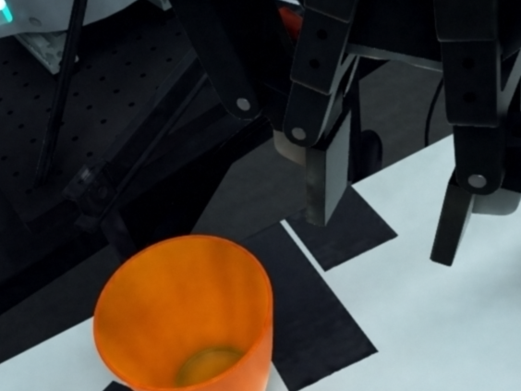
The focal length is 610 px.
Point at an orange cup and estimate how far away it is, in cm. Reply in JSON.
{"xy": [173, 305], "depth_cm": 30.9}
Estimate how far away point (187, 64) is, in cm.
42.3
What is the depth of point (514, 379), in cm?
28.8
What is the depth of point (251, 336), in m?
0.31
